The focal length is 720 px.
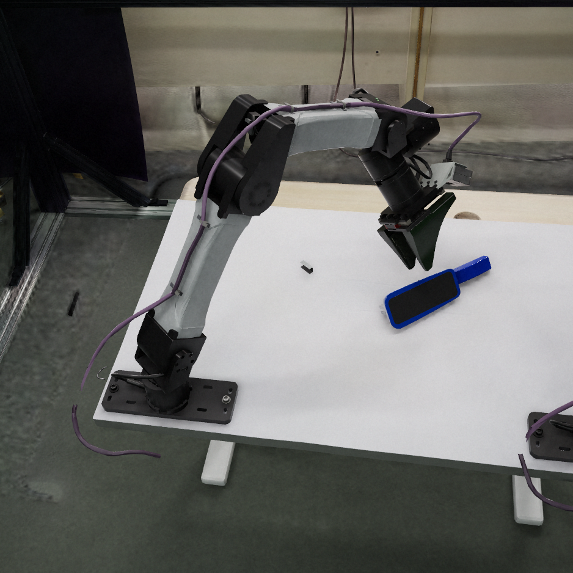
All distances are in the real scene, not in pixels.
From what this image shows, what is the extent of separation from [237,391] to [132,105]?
4.292ft

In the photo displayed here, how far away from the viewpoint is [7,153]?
2405 millimetres

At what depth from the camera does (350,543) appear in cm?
157.8

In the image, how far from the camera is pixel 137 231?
2299mm

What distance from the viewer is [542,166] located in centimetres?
239.7

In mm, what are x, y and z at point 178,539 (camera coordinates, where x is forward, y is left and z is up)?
(1606, 244, -568)

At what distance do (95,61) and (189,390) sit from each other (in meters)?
1.334

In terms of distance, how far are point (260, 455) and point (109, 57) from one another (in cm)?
118.2

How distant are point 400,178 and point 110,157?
146.7 cm

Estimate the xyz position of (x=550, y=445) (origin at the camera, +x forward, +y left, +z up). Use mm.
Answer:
(984, -361, -218)

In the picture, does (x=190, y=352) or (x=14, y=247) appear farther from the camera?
(x=14, y=247)

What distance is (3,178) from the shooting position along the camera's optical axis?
2527 mm

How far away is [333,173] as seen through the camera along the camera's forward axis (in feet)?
7.993

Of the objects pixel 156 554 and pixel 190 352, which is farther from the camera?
pixel 156 554

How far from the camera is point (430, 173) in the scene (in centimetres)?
113.0

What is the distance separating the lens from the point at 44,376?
6.340 ft

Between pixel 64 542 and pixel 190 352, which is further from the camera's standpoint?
pixel 64 542
